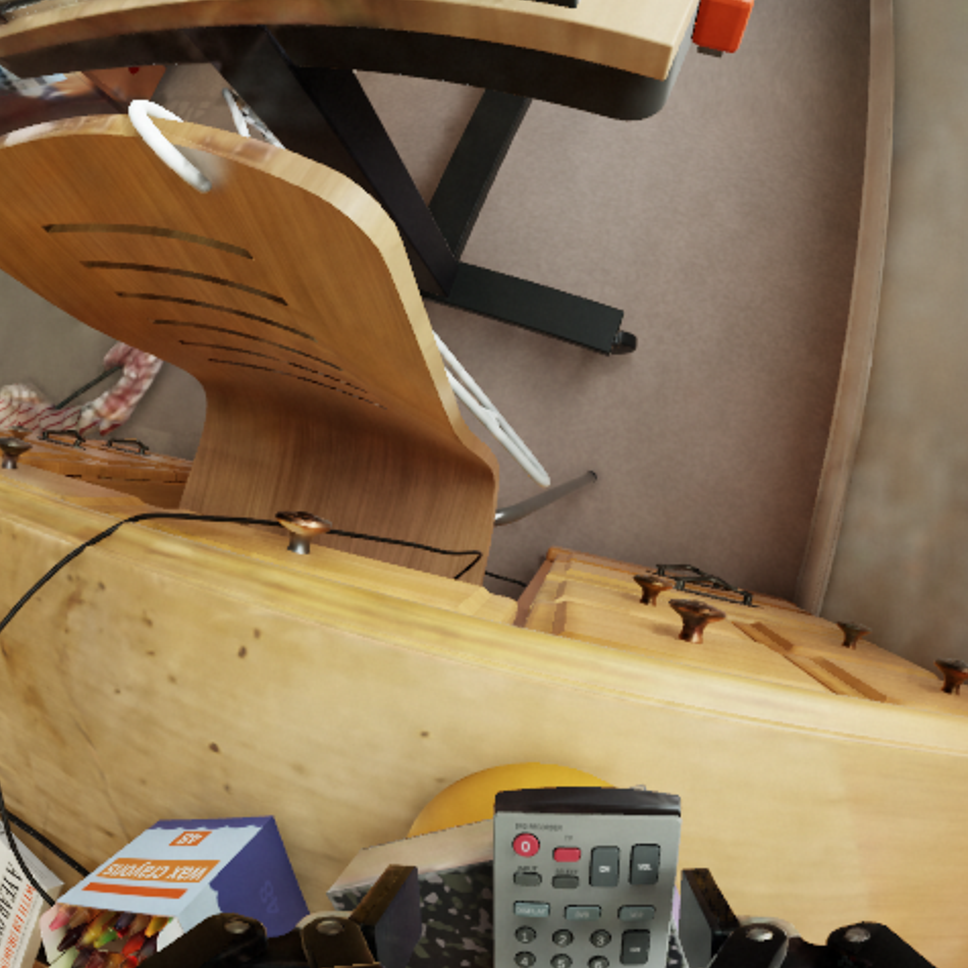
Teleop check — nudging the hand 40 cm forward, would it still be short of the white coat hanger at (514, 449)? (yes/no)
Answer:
no
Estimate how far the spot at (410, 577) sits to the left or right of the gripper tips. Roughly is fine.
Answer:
left: 8 cm
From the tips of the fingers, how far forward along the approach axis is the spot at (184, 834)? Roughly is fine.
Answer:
8 cm
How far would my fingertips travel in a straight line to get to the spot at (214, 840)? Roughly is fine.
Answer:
17 cm
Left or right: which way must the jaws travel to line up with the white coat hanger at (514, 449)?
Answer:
left
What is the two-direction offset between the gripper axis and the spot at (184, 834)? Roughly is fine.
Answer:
left: 17 cm; down: 3 cm
